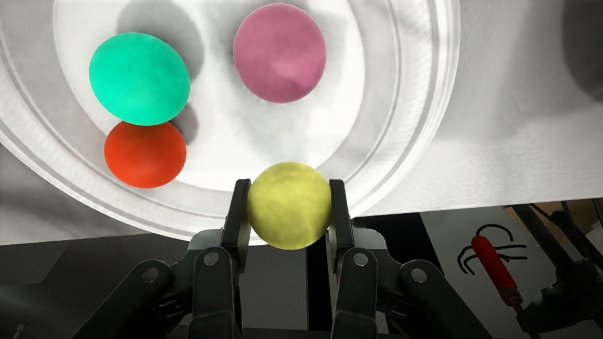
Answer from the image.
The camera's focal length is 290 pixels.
Lateral offset, tool tip to the red ball located at (142,147)? -> Left: 7.2 centimetres
Identify the one nearer the gripper fingertips: the green ball located at (141,73) or the pink ball located at (279,72). -> The pink ball
